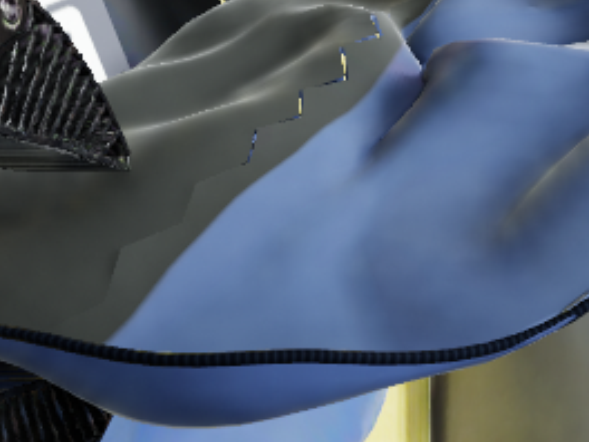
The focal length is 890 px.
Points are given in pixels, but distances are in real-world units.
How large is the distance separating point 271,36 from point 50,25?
14.2 centimetres

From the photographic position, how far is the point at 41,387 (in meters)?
0.160

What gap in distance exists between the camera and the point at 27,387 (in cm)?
15.7

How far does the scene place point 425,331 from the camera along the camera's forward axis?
15.3 centimetres

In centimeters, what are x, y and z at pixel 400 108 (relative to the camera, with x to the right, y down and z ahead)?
(3.0, -3.2, 24.7)

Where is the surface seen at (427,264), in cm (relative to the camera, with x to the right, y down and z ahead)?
(2.5, 0.8, 16.7)

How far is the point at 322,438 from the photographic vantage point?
1.247ft

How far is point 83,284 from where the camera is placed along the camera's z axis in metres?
0.181

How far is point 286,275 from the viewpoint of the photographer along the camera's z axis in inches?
7.05

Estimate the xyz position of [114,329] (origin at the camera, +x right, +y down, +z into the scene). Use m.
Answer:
(-0.032, 0.020, 0.172)

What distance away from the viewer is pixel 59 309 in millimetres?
174

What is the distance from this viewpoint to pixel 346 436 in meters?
0.393

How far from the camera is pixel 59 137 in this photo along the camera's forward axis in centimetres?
16.9
